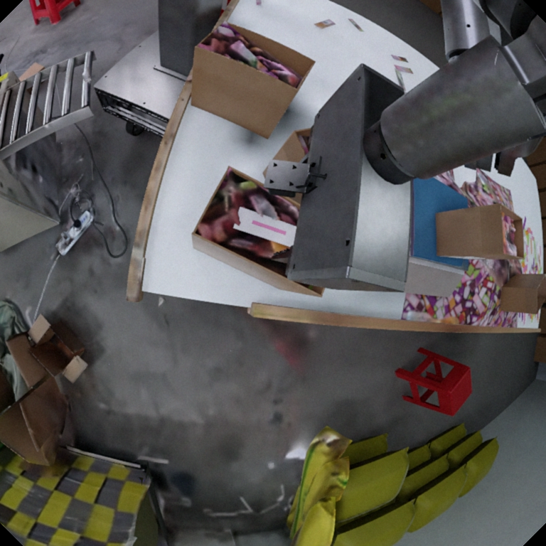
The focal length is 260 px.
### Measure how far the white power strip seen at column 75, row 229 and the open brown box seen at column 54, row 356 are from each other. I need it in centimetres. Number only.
59.3

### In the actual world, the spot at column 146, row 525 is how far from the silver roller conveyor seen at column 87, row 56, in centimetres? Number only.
189.1

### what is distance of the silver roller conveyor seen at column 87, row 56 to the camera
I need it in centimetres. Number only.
44.6

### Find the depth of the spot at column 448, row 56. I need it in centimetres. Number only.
21.5

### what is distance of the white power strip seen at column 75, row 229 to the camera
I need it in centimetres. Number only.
90.8

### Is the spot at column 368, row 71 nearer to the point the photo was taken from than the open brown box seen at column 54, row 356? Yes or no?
Yes.

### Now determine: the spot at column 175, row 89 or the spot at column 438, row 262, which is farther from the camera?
spot at column 175, row 89

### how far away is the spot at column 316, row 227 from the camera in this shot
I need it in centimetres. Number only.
16.6

